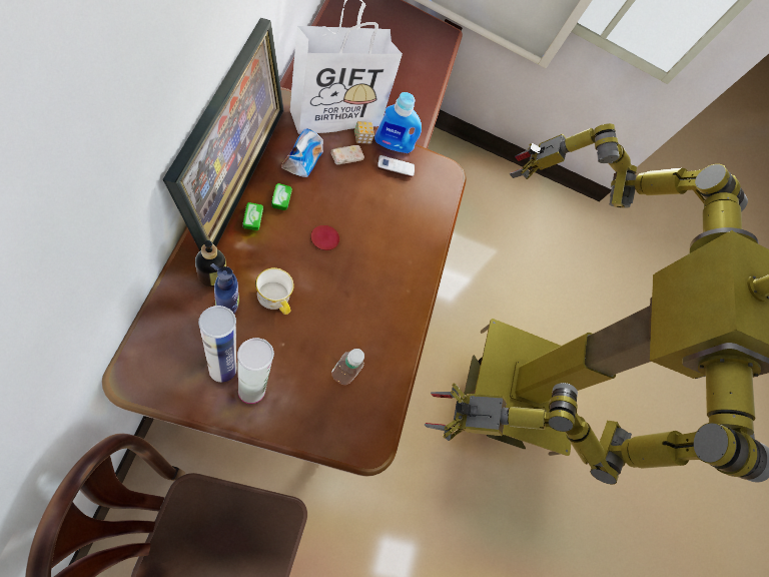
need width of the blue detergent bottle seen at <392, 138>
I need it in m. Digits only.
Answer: 0.14
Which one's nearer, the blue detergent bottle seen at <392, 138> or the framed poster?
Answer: framed poster
